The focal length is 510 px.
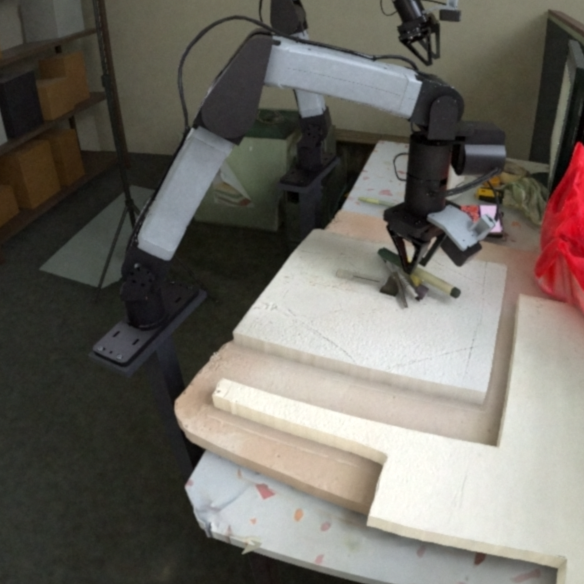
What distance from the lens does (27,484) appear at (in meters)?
1.229

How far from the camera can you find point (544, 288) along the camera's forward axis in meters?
0.750

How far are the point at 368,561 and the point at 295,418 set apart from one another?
0.181 metres

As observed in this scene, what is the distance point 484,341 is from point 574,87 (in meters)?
0.521

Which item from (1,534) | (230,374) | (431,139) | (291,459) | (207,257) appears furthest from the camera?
(207,257)

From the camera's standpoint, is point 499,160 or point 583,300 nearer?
point 499,160

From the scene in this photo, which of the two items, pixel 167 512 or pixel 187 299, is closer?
pixel 187 299

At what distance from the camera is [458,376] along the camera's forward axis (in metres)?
0.599

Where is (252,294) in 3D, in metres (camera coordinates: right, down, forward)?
(-0.149, 0.010, 1.906)

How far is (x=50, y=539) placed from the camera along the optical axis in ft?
3.608

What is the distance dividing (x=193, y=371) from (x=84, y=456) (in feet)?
1.467

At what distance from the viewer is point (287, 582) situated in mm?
1034

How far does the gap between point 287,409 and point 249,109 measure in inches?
13.55

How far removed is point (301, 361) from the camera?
2.172 feet

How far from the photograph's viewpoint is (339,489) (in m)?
0.512

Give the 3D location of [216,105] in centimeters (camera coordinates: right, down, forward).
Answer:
(-8.5, -20.8, 53.4)

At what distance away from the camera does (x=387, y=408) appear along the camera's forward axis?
0.598 m
